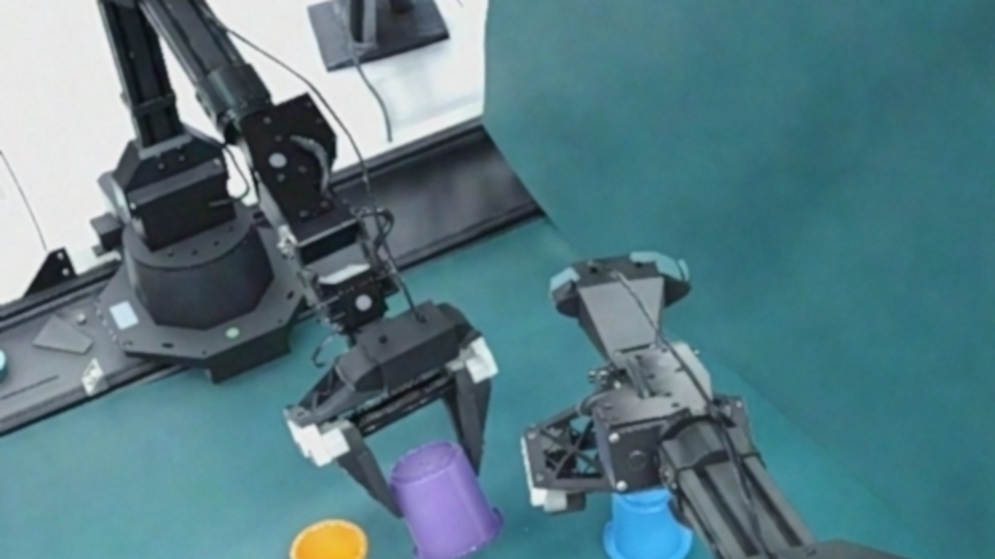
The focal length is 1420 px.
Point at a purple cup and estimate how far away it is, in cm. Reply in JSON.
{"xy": [430, 479], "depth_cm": 102.8}
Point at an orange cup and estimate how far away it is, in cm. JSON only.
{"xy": [342, 547], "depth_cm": 117.3}
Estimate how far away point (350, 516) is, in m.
1.246
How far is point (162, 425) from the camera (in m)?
1.337
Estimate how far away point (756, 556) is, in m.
0.599
